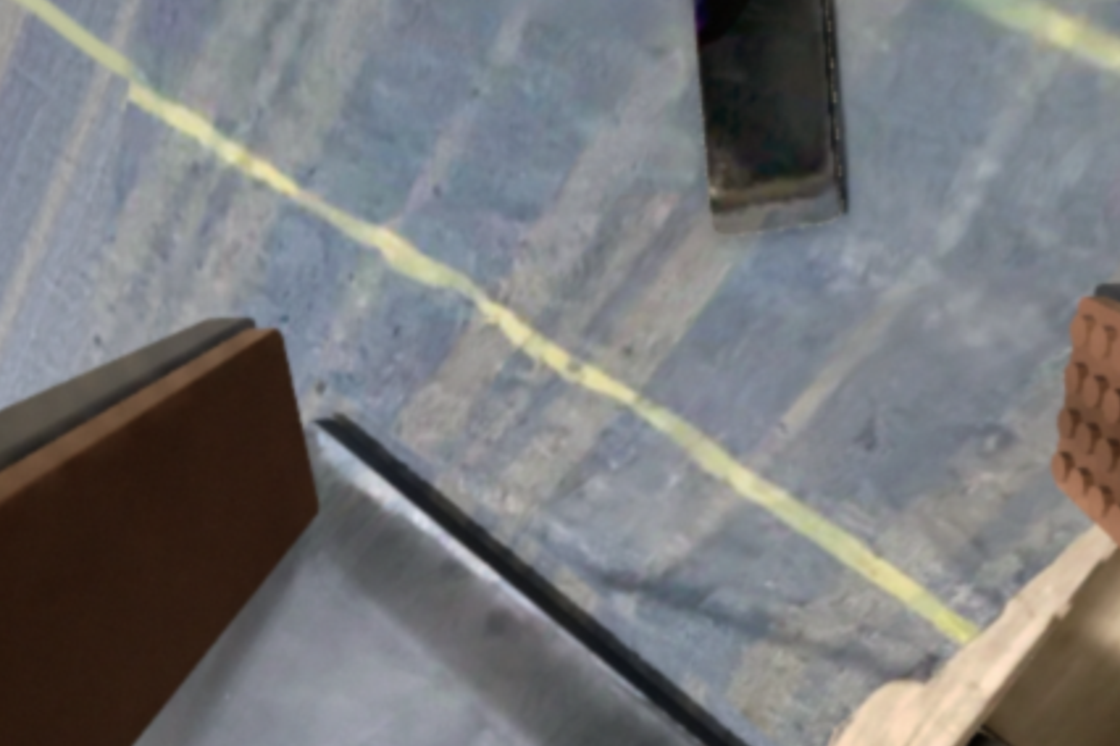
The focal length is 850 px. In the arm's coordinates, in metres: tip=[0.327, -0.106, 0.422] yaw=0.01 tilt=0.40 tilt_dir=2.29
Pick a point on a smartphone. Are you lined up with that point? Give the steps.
Smartphone: at (761, 114)
Spot straight below the gripper: (857, 357)
Gap right in the image ≈ -0.051 m
Gap up in the image ≈ 0.144 m
Image right, in the arm's axes = (cos(yaw), sin(yaw)) = (cos(0.01), sin(0.01)) = (1.000, 0.010)
Image up, in the arm's axes = (-sin(yaw), cos(yaw)) = (-0.010, 1.000)
Move = gap right × image right + gap up × image up = -0.051 × (1.000, 0.010) + 0.144 × (-0.010, 1.000) = (-0.052, 0.143) m
Target = tip + move = (0.327, -0.106) + (-0.052, 0.143) = (0.275, 0.037) m
Length of the move = √((-0.052)² + 0.143²) = 0.152 m
Lined up (within 0.02 m)? 0.152 ≥ 0.02, so no
